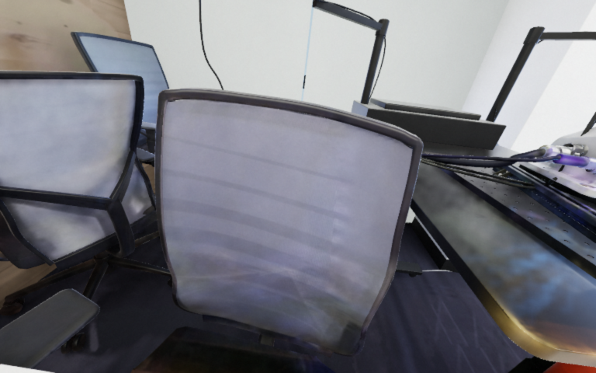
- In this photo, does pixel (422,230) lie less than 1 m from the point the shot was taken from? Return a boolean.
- False
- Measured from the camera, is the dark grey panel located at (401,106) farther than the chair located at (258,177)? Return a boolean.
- True
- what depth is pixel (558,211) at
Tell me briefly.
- Close to 0.325 m.
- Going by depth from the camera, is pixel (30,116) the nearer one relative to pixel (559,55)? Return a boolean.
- True
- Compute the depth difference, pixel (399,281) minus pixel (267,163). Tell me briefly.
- Pixel (399,281) is 0.928 m farther back.
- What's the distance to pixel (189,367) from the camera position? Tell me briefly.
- Around 0.448 m.
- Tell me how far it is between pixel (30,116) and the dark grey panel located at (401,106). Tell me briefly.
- approx 1.091 m
